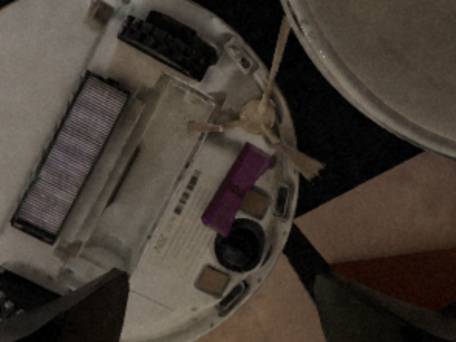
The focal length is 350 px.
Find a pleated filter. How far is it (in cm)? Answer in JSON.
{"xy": [64, 172], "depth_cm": 29.9}
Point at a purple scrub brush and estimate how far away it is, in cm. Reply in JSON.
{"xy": [214, 214], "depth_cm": 28.2}
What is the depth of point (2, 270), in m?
0.312
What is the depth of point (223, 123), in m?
0.325
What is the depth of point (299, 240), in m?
0.553
